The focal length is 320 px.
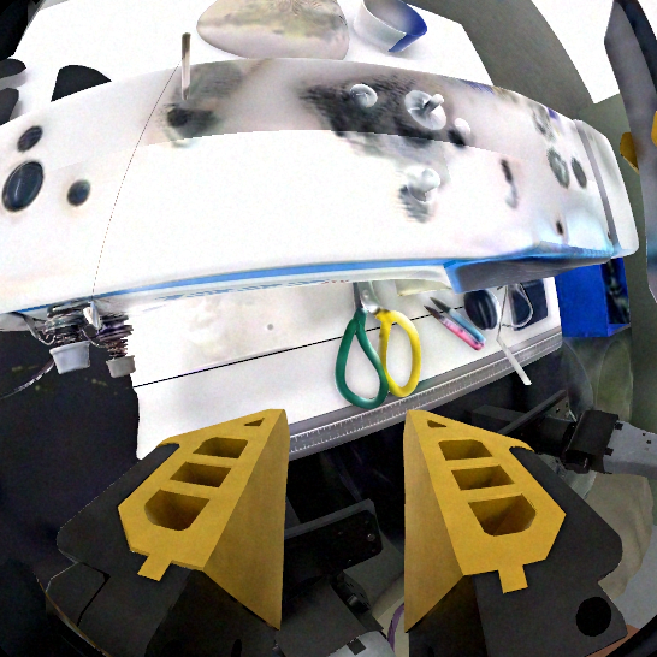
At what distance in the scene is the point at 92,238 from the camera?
0.253 ft

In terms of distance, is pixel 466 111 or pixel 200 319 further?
pixel 200 319

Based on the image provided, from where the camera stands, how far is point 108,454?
0.252 metres

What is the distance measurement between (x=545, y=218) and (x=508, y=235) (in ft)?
0.142

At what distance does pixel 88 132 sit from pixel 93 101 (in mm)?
15

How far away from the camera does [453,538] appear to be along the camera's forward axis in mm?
36

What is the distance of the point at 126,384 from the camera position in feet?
0.880

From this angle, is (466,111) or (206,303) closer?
(466,111)

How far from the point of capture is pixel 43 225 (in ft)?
0.231

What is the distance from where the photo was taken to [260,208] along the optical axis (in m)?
0.095

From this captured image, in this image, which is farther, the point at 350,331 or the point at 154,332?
the point at 350,331

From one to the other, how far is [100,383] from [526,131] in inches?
15.59

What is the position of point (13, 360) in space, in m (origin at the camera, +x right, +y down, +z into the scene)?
(-0.309, 0.030, 0.209)

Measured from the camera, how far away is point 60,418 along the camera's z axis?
233 millimetres

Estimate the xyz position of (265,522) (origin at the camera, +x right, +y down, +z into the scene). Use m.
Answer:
(-0.014, 0.043, 0.062)

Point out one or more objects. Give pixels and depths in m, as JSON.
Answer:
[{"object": "white sewing machine", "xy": [190, 205], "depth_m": 0.088}, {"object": "dark blue square case", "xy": [532, 294], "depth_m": 0.447}, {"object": "pink blue utensils", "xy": [442, 318], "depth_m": 0.383}, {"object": "round tub", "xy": [396, 35], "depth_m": 0.339}, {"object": "beige rounded slab", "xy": [265, 10], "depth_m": 0.275}]

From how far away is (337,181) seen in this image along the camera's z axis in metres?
0.104

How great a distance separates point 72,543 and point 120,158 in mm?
103
